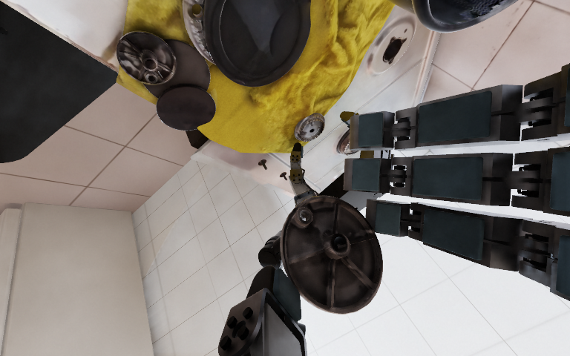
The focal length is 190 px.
Input: What is the distance between the camera and the black burner cap at pixel (179,106)? Use centimetres.
Output: about 25.2 centimeters
Input: i need the depth for the point at (147,203)
Use centimetres.
Output: about 157.1 centimeters
Input: Does the point at (182,219) or the point at (309,264) sit farther from the camera?
Output: the point at (182,219)
Input: How far does the camera sit from the point at (113,236)? Use centimetres.
Output: about 135.1 centimeters
